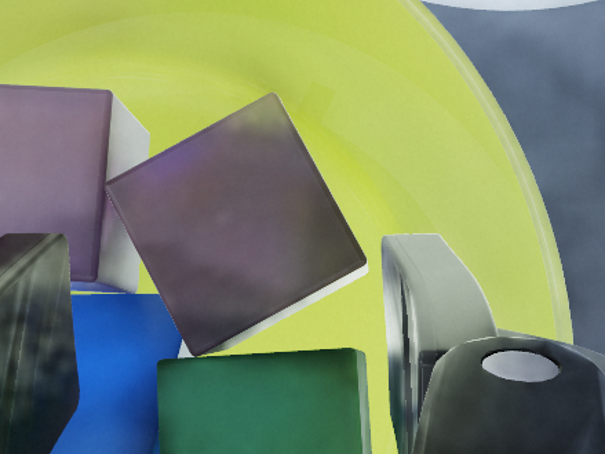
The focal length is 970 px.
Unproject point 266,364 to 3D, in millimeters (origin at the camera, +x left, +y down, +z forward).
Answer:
(4, 17, 120)

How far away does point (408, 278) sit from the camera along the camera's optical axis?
93mm

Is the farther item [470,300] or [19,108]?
[19,108]

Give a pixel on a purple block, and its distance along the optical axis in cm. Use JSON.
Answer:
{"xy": [237, 269], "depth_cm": 12.2}

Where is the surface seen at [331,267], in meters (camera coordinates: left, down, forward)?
(-0.004, 0.005, 0.121)

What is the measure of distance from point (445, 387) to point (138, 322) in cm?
8.6

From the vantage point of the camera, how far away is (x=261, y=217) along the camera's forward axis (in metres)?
0.123

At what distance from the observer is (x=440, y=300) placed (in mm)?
86

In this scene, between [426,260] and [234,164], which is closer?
[426,260]

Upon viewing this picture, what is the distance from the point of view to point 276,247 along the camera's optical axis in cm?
12.2

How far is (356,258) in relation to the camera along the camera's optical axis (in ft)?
0.398

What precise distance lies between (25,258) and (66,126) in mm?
33

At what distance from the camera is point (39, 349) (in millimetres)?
101

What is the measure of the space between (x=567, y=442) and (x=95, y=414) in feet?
0.268

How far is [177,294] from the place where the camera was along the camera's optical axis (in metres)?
0.123

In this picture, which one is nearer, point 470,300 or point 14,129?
point 470,300

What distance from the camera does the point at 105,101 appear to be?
127 mm

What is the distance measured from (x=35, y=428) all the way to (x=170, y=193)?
37 mm
